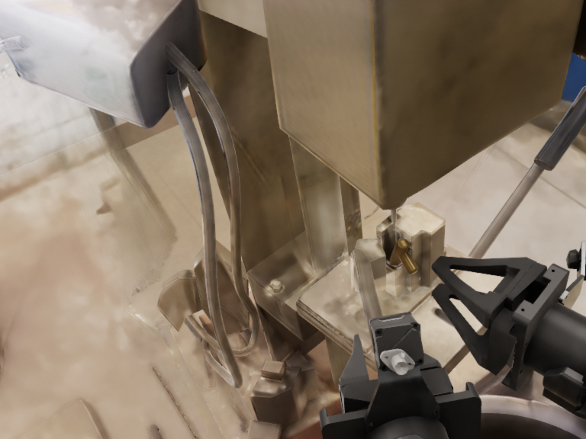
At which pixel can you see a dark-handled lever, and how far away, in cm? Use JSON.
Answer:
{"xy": [562, 144], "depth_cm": 65.0}

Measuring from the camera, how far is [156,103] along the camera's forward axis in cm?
49.9

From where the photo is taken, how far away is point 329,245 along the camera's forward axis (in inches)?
27.34

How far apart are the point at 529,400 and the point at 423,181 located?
625 mm

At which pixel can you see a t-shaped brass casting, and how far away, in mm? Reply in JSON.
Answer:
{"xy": [399, 255], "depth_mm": 586}

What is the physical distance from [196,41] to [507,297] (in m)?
0.315

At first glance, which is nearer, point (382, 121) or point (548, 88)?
point (382, 121)

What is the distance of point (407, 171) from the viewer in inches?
14.91

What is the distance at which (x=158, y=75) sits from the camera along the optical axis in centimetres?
48.0

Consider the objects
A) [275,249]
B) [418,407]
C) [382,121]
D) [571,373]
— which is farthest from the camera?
[275,249]

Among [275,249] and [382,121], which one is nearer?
[382,121]

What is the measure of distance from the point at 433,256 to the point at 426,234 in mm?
35

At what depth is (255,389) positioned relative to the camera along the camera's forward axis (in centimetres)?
82.3

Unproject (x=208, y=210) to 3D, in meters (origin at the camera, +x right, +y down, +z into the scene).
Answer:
(-0.073, -0.008, 0.549)

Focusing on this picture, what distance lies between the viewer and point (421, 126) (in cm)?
36.6

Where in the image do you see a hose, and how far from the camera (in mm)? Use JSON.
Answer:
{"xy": [194, 78], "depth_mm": 494}

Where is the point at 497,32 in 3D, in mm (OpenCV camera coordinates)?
(118, -108, 359)

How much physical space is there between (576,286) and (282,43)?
311 millimetres

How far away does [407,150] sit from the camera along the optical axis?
369 mm

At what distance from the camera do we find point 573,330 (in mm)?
462
